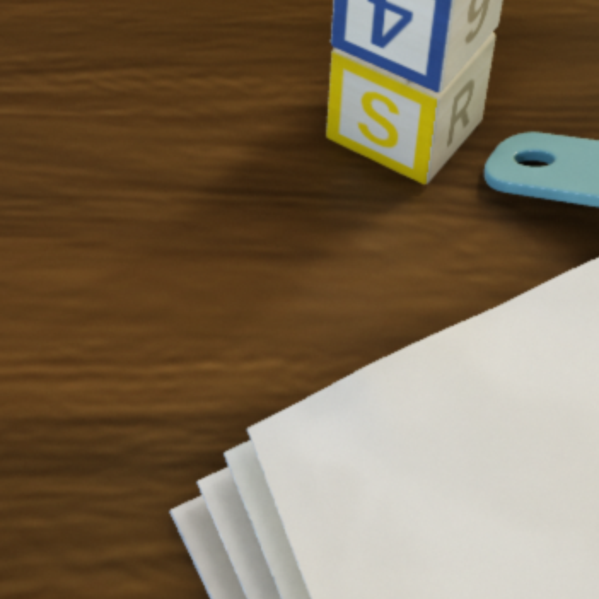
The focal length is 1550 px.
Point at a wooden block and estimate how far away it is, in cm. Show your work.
Location: (383, 127)
Opposite edges: (329, 100), (482, 109)
Size in pixels = √((482 − 329)² + (109 − 100)²) = 153 px
Real size ≈ 3.9 cm
Distance from the camera = focal length × real size ÷ size in pixels = 1550 × 3.9 ÷ 153 = 39.5 cm
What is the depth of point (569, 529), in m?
0.288
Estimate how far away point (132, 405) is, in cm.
32.4
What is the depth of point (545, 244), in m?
0.361
